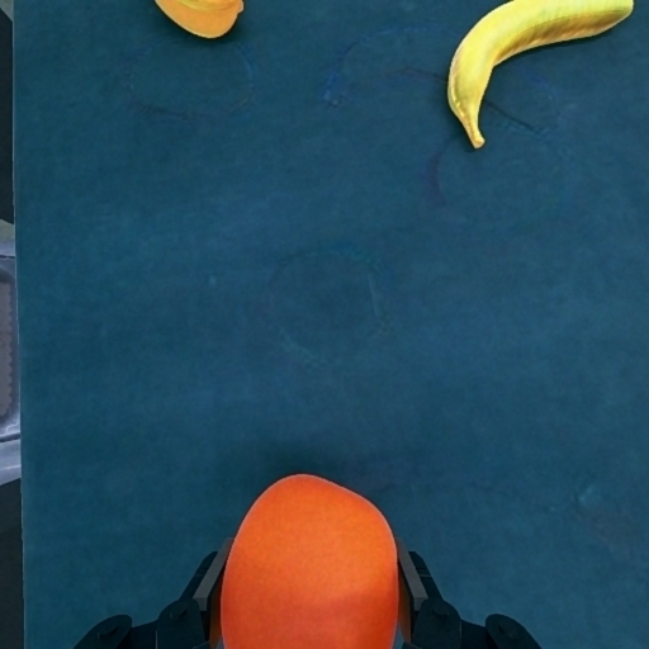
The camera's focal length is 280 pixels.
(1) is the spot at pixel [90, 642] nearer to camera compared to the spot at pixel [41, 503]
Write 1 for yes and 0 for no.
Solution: 1
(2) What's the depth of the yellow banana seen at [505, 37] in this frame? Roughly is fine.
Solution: Estimated at 22 centimetres.
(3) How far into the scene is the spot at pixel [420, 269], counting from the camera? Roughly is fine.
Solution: About 22 centimetres.
